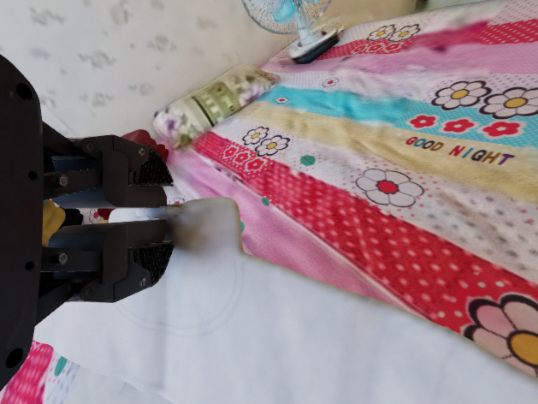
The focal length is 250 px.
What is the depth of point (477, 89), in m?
0.473
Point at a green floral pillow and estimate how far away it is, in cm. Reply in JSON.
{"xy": [225, 100], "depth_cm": 91.5}
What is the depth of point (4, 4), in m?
0.710
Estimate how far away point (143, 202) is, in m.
0.150
